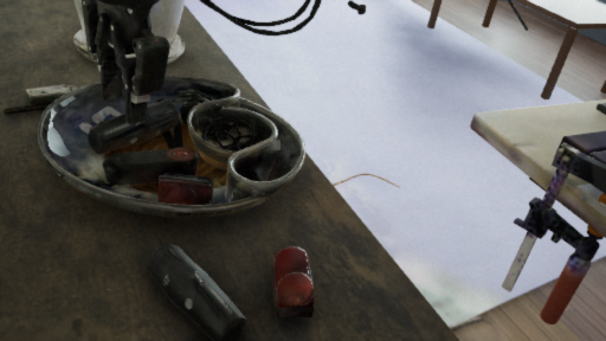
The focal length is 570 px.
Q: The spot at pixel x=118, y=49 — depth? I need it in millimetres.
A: 556 mm.
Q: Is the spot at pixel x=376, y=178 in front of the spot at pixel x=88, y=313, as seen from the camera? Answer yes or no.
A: No.
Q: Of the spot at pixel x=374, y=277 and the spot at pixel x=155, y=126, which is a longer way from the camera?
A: The spot at pixel x=155, y=126.
